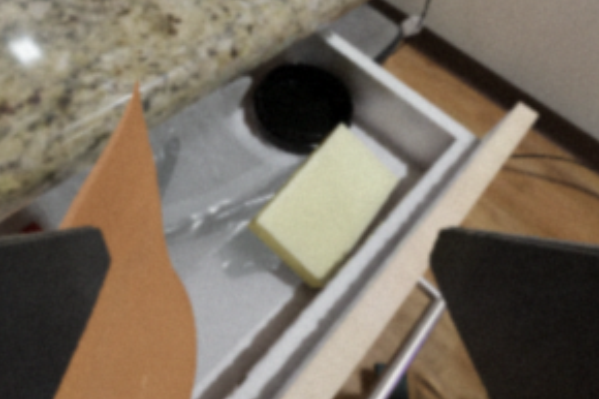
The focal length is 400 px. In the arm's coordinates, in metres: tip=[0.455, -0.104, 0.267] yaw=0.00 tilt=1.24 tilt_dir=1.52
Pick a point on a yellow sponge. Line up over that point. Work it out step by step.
Yellow sponge: at (329, 185)
Spot straight below the gripper: (218, 363)
Error right in the picture ≈ 0.074 m
Error up in the picture ≈ 0.119 m
Picture right, in the arm's axes = (cos(yaw), sin(yaw)) = (cos(0.00), sin(0.00)) = (1.000, 0.000)
Picture up, in the arm's axes = (-sin(yaw), cos(yaw)) = (0.000, 1.000)
Move = error right · picture right + error up · picture up = 0.074 · (1.000, 0.000) + 0.119 · (0.000, 1.000) = (0.074, 0.119) m
Goal = tip + move = (0.455, -0.104) + (0.074, 0.119) = (0.529, 0.015) m
Distance to move = √(0.074² + 0.119²) = 0.140 m
Lined up before moving (within 0.02 m)? 0.140 ≥ 0.02, so no
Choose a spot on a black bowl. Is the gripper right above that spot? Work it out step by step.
Black bowl: at (284, 116)
Spot straight below the gripper: (218, 363)
Error right in the picture ≈ 0.049 m
Error up in the picture ≈ 0.213 m
Picture right, in the arm's axes = (cos(yaw), sin(yaw)) = (cos(0.00), sin(0.00)) = (1.000, 0.000)
Picture up, in the arm's axes = (-sin(yaw), cos(yaw)) = (0.000, 1.000)
Move = error right · picture right + error up · picture up = 0.049 · (1.000, 0.000) + 0.213 · (0.000, 1.000) = (0.049, 0.213) m
Goal = tip + move = (0.455, -0.104) + (0.049, 0.213) = (0.504, 0.109) m
Distance to move = √(0.049² + 0.213²) = 0.219 m
Lined up (within 0.02 m)? 0.219 ≥ 0.02, so no
